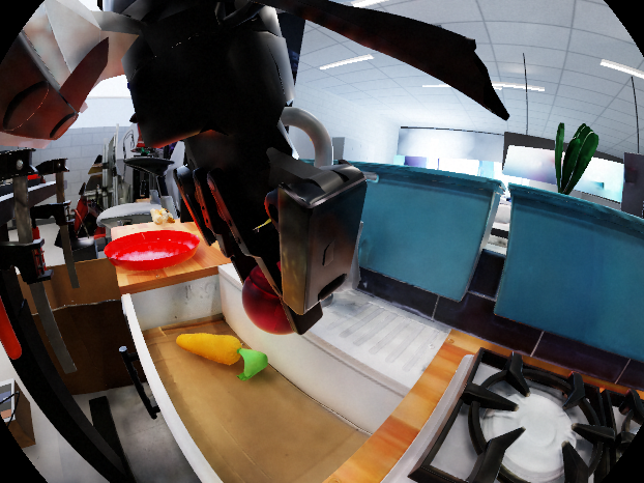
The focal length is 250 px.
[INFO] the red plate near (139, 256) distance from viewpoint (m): 0.356
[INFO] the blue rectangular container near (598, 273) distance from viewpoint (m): 0.116
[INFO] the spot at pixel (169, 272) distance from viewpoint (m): 0.331
